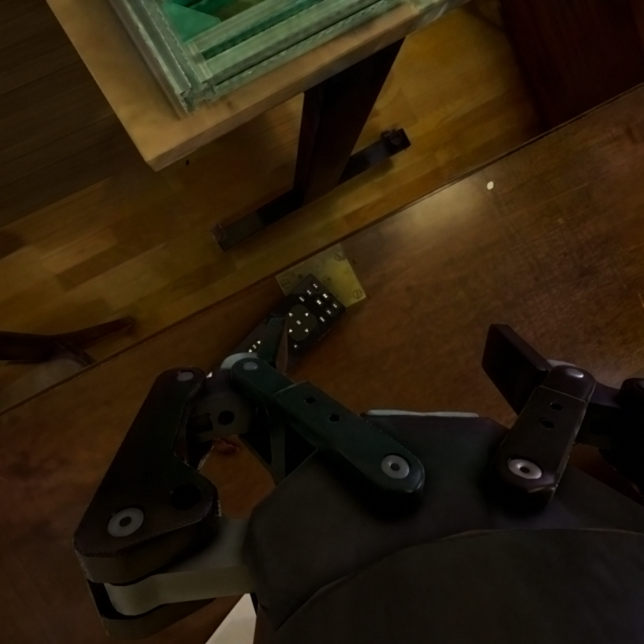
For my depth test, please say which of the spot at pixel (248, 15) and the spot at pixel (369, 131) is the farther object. The spot at pixel (369, 131).
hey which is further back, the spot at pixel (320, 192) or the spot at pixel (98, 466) The spot at pixel (320, 192).
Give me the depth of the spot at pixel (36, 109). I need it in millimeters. 1077 mm.
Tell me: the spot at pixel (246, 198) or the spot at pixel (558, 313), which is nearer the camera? The spot at pixel (558, 313).
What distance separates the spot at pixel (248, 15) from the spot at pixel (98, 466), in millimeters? 459 mm.
